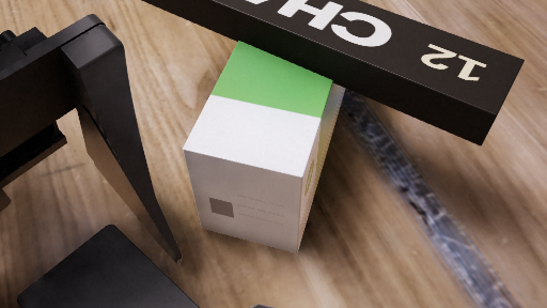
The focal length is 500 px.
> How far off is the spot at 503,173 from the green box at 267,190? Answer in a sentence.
A string stretched from the green box at 267,190 to the spot at 503,173 would measure 165mm.
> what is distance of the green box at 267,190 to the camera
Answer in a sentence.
Seen from the camera, the green box at 267,190 lies at a depth of 241mm.
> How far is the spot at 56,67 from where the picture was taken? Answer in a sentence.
The distance from the camera to the spot at 56,67 is 193mm.
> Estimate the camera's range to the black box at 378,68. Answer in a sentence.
From the lens, the black box at 378,68 is about 239mm away.
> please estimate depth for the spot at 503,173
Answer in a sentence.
The spot at 503,173 has a depth from the camera of 316mm.
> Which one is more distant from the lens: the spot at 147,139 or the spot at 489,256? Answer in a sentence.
Between the spot at 147,139 and the spot at 489,256, the one lying at greater depth is the spot at 147,139.
